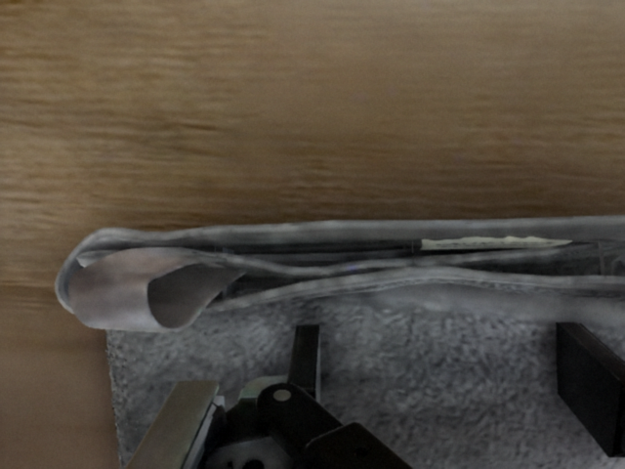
lens-to-pixel (x=370, y=399) distance ... 160 mm
real distance pixel (x=379, y=405) to pixel (x=263, y=13) ... 124 mm
pixel (x=266, y=98) depth estimate ... 156 mm
